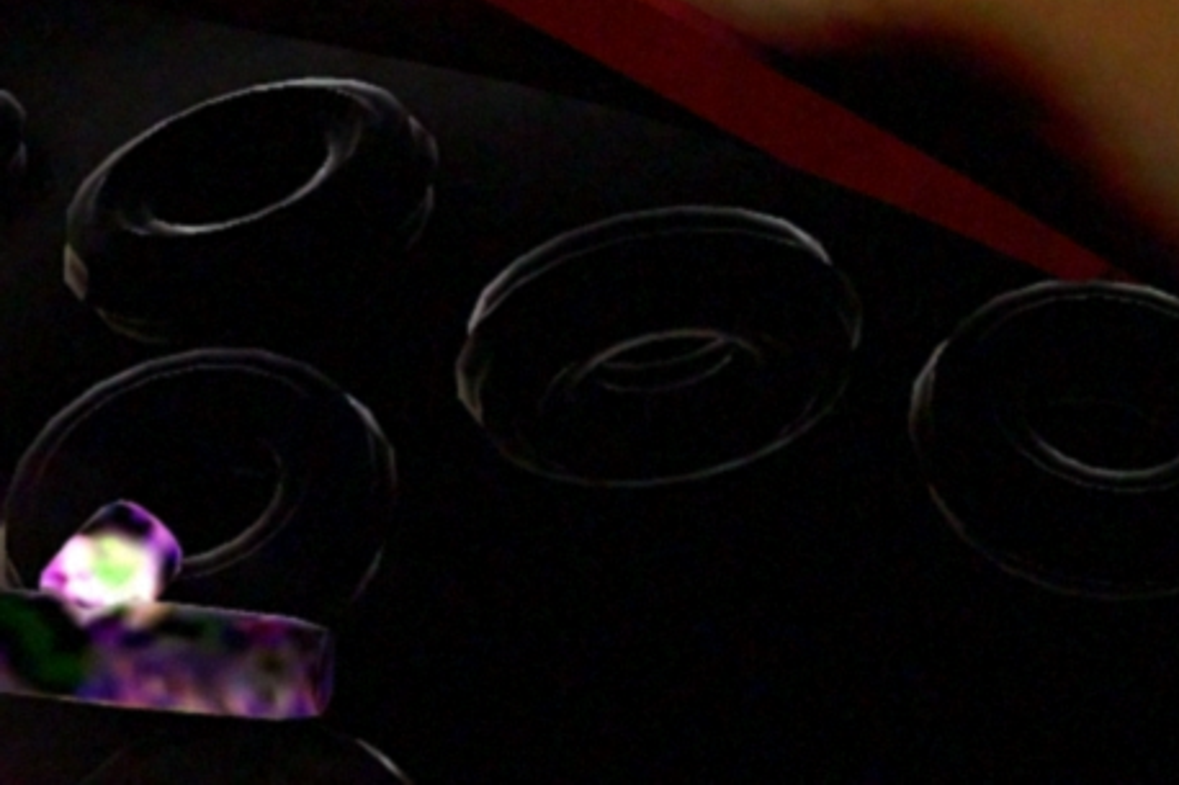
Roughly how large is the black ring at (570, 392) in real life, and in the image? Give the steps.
Physical span ~ 5.1 cm
Opposite edges: (458, 375), (862, 317)
Span in pixels = sqrt((862 - 458)**2 + (375 - 317)**2) = 408 px
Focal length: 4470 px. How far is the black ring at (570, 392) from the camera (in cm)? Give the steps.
Depth = focal length * physical span / span in pixels = 4470 * 5.1 / 408 = 55.9 cm
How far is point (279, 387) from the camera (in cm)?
57.6
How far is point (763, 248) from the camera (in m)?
0.55
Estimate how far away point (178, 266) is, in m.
0.60
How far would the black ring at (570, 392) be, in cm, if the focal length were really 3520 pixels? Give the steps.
Depth = focal length * physical span / span in pixels = 3520 * 5.1 / 408 = 44.0 cm
